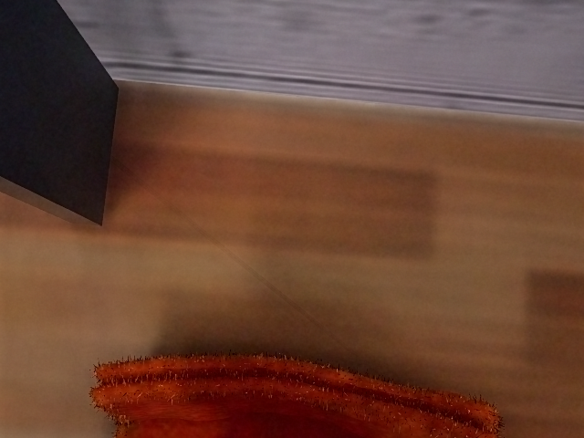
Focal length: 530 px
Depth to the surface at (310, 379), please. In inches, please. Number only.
5.2
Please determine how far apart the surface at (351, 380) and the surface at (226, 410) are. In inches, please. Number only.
1.4
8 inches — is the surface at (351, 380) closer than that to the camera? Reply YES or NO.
YES
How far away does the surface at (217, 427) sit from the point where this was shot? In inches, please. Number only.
5.9
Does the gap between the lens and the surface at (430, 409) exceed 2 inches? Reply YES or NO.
YES
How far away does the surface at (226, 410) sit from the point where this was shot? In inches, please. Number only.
5.7
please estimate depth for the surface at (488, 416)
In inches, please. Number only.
5.0
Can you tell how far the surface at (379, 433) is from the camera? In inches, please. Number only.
5.3
